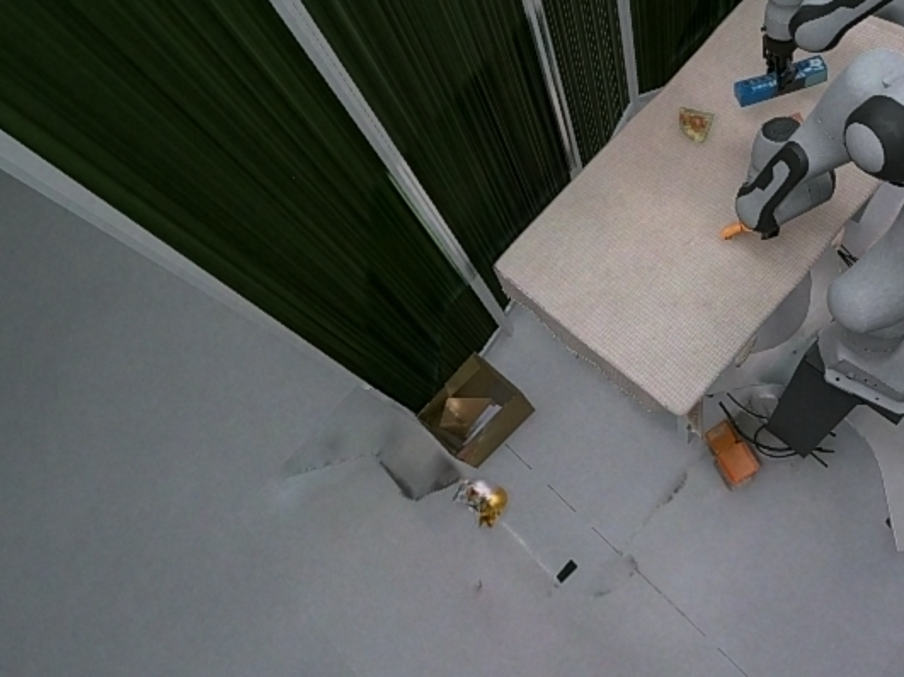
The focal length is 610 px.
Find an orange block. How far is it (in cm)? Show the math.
Position in the image: (727, 453)
Edges: (714, 427), (747, 476)
Apparent size = sqrt((747 - 714)^2 + (476 - 427)^2) = 59 px
True size: about 17.1 cm
Depth = focal length * true size / apparent size = 610 * 17.1 / 59 = 176.8 cm
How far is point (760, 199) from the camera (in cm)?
108.1
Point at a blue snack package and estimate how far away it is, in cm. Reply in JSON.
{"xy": [756, 85], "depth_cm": 144.7}
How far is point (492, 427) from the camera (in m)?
1.908
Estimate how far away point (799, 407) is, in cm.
156.4
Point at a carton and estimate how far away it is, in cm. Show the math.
Position in the image: (489, 410)
Edges: (441, 444), (506, 379)
Apparent size = sqrt((506 - 441)^2 + (444 - 379)^2) = 92 px
True size: about 30.6 cm
Depth = focal length * true size / apparent size = 610 * 30.6 / 92 = 202.9 cm
